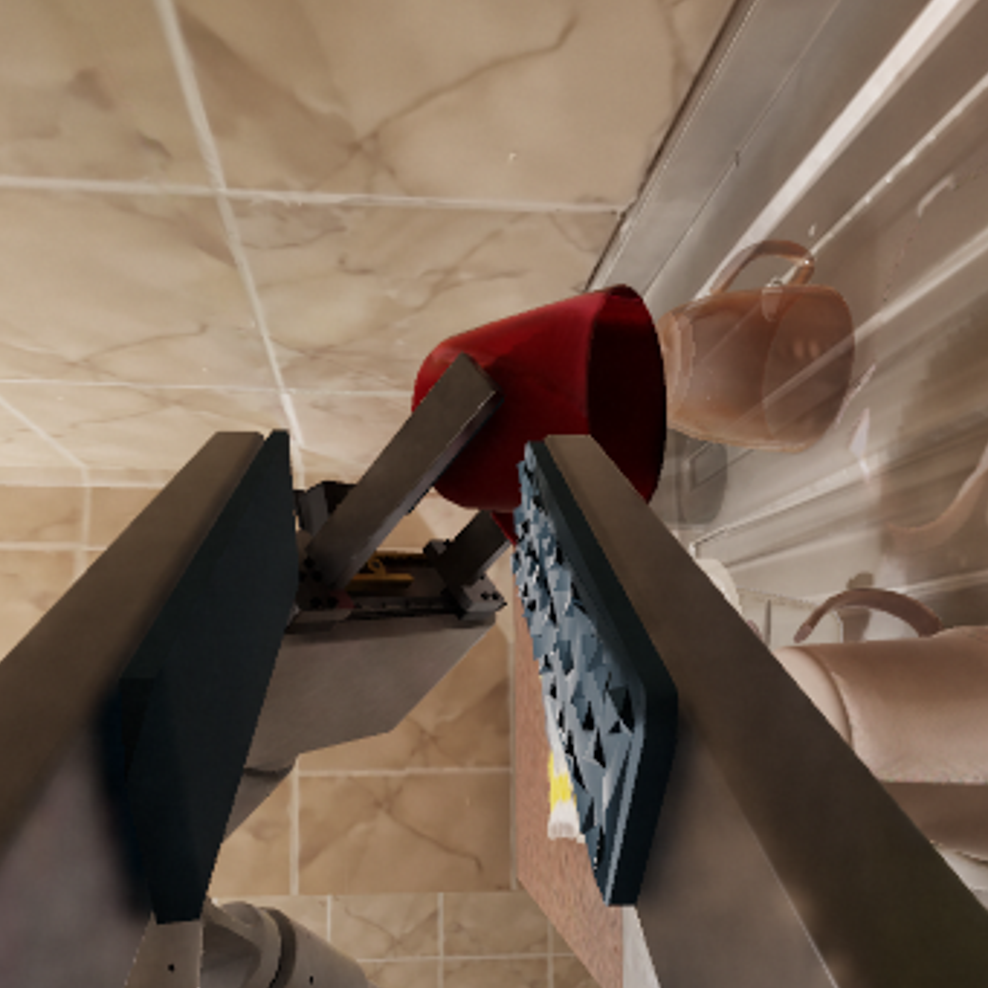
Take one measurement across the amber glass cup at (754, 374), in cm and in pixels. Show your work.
Physical size ≈ 10.3 cm
Edge pixels: (754, 243), (754, 449)
Apparent size = 449 - 243 = 206 px
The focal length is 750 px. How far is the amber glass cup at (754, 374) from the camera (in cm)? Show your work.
Depth = focal length * physical size / apparent size = 750 * 10.3 / 206 = 37.5 cm
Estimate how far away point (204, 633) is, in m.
0.053
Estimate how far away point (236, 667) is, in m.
0.063
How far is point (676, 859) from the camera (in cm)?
4.4
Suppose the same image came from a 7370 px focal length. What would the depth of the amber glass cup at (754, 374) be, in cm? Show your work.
Depth = focal length * physical size / apparent size = 7370 * 10.3 / 206 = 368.5 cm
